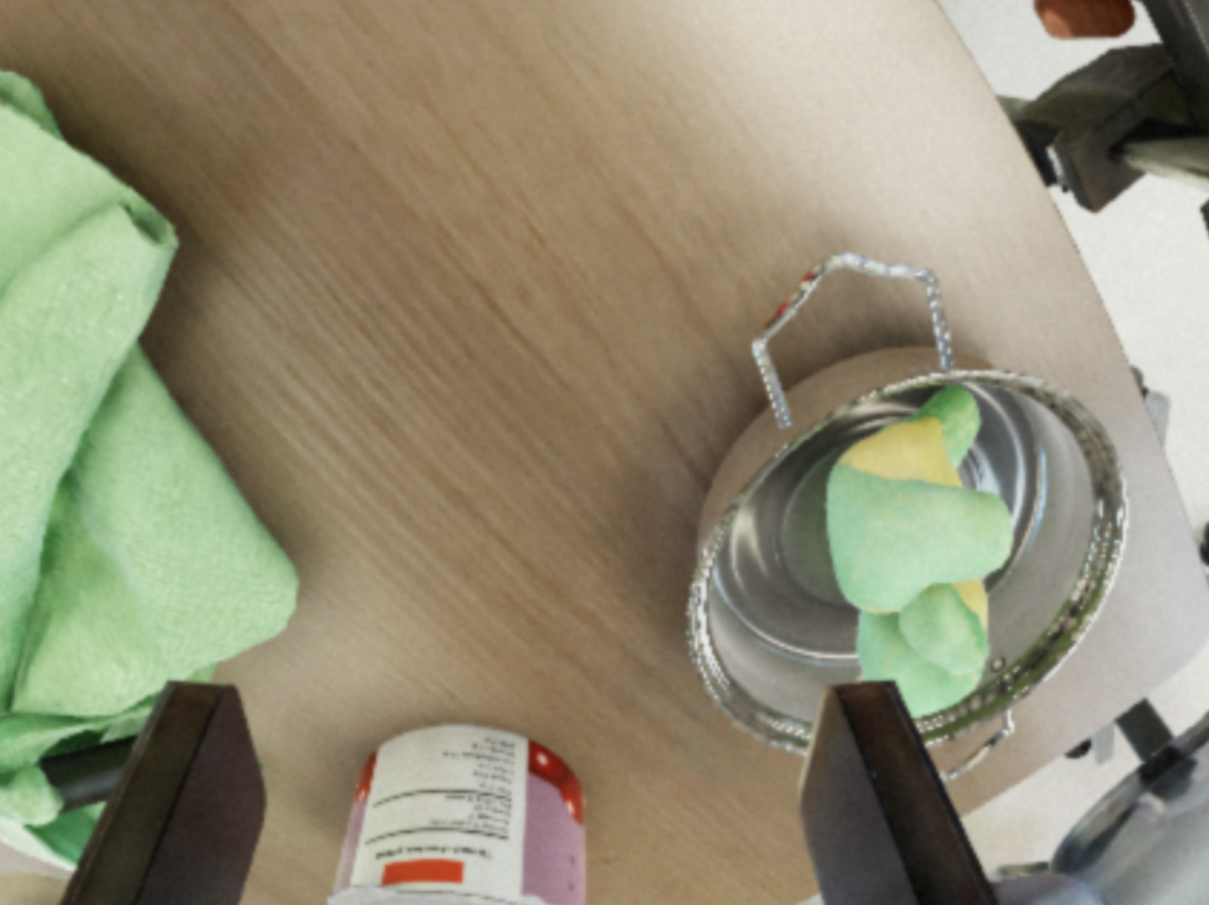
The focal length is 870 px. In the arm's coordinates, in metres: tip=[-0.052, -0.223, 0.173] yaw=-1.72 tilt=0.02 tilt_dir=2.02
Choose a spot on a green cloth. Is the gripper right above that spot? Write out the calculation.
Green cloth: at (38, 438)
Where the gripper would land: (542, 393)
Error right in the picture ≈ -0.097 m
Error up in the picture ≈ 0.004 m
Picture right, in the arm's axes = (cos(yaw), sin(yaw)) = (cos(-1.72), sin(-1.72)) = (-0.149, -0.989)
Picture up, in the arm's axes = (-sin(yaw), cos(yaw)) = (0.989, -0.149)
Move = error right × picture right + error up × picture up = -0.097 × (-0.149, -0.989) + 0.004 × (0.989, -0.149) = (0.018, 0.095) m
New position = tip + move = (-0.052, -0.223) + (0.018, 0.095) = (-0.034, -0.128) m
Distance to move = √(0.018² + 0.095²) = 0.097 m
Lined up (within 0.02 m)? 0.097 ≥ 0.02, so no
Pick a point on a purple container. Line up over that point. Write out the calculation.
Purple container: at (472, 828)
Where the gripper would land: (542, 393)
Error right in the picture ≈ -0.015 m
Error up in the picture ≈ -0.095 m
Picture right, in the arm's axes = (cos(yaw), sin(yaw)) = (cos(-1.72), sin(-1.72)) = (-0.149, -0.989)
Picture up, in the arm's axes = (-sin(yaw), cos(yaw)) = (0.989, -0.149)
Move = error right × picture right + error up × picture up = -0.015 × (-0.149, -0.989) + (-0.095) × (0.989, -0.149) = (-0.092, 0.029) m
New position = tip + move = (-0.052, -0.223) + (-0.092, 0.029) = (-0.144, -0.194) m
Distance to move = √((-0.092)² + 0.029²) = 0.096 m
Already lined up (within 0.02 m)? 0.096 ≥ 0.02, so no
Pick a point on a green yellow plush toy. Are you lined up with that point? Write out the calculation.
Green yellow plush toy: at (908, 561)
Where the gripper would land: (542, 393)
Error right in the picture ≈ 0.065 m
Error up in the picture ≈ -0.011 m
Picture right, in the arm's axes = (cos(yaw), sin(yaw)) = (cos(-1.72), sin(-1.72)) = (-0.149, -0.989)
Picture up, in the arm's axes = (-sin(yaw), cos(yaw)) = (0.989, -0.149)
Move = error right × picture right + error up × picture up = 0.065 × (-0.149, -0.989) + (-0.011) × (0.989, -0.149) = (-0.021, -0.063) m
New position = tip + move = (-0.052, -0.223) + (-0.021, -0.063) = (-0.073, -0.286) m
Distance to move = √((-0.021)² + (-0.063)²) = 0.066 m
Lined up (within 0.02 m)? 0.066 ≥ 0.02, so no
